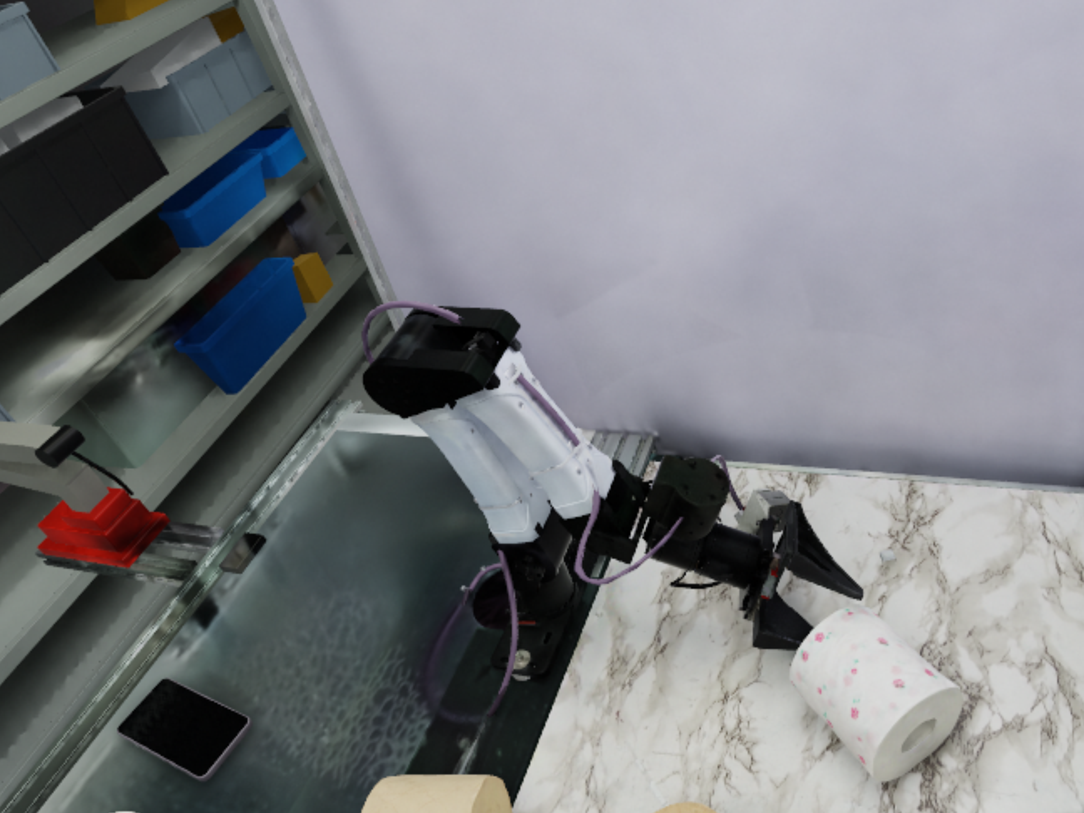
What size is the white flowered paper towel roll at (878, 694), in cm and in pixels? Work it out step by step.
Actual size ≈ 15.2 cm
Opposite edges: (813, 629), (934, 750)
Apparent size = √((934 - 813)² + (750 - 629)²) = 171 px
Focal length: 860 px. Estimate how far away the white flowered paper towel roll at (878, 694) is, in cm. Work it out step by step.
Depth = focal length × actual size / apparent size = 860 × 15.2 / 171 = 76.4 cm
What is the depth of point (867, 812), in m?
0.775
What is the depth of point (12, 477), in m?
1.219
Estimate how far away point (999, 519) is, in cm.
99.0
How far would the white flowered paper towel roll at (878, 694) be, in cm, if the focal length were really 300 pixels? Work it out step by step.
Depth = focal length × actual size / apparent size = 300 × 15.2 / 171 = 26.7 cm
